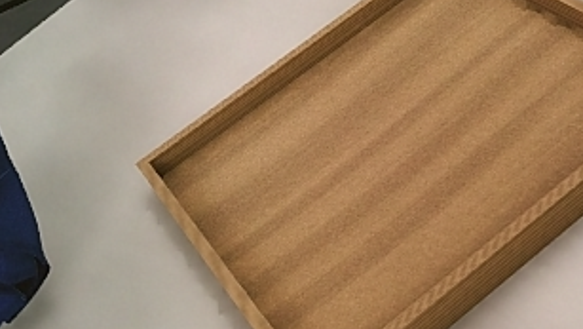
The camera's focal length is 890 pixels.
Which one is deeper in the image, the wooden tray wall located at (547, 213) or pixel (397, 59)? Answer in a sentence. Pixel (397, 59) is further.
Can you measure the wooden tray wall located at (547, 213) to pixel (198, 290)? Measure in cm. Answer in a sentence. I'd say 22.6 cm.
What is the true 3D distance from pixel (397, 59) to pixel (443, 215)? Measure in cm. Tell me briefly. Just about 15.5 cm.
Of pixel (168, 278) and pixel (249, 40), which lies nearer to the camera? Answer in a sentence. Pixel (168, 278) is closer.
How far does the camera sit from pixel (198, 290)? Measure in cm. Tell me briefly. Maybe 56.9 cm.
